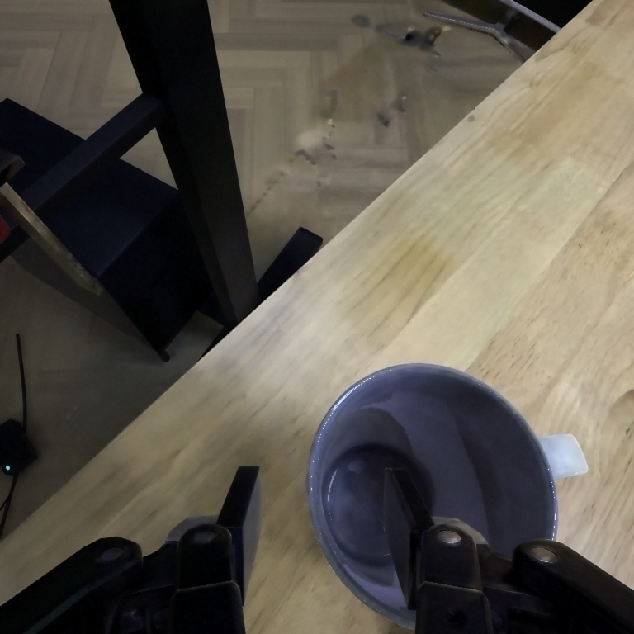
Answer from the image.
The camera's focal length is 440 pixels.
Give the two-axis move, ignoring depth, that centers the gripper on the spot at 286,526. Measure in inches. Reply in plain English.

That's 0.8 inches to the left and 2.8 inches down.

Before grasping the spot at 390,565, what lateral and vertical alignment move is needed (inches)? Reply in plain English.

Move the gripper 1.5 inches to the right and 3.3 inches down.

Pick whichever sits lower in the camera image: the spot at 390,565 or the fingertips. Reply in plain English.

The spot at 390,565 is lower in the camera image.

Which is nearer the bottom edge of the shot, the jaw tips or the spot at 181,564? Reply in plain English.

The spot at 181,564 is nearer the bottom of the shot than the jaw tips.

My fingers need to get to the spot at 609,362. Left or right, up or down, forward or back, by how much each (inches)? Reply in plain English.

The fingertips need to go 7.9 inches to the right, 0.5 inches up and 6.4 inches forward.

